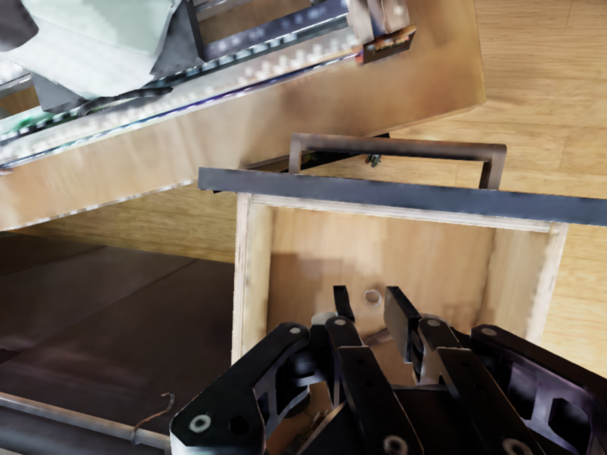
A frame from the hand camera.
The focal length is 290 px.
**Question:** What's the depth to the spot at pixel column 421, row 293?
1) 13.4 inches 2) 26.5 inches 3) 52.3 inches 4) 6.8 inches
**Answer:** 1

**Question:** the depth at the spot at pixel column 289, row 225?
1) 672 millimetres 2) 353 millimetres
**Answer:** 2

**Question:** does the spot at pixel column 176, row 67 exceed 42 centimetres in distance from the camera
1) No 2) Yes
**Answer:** 1

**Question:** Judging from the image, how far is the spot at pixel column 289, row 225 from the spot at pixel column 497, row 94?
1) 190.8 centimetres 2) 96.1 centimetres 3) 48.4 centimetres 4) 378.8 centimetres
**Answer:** 2

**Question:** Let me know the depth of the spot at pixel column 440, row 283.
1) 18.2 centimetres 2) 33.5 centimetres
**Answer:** 2

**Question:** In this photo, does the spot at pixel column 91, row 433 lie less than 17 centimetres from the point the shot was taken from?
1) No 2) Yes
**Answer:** 1

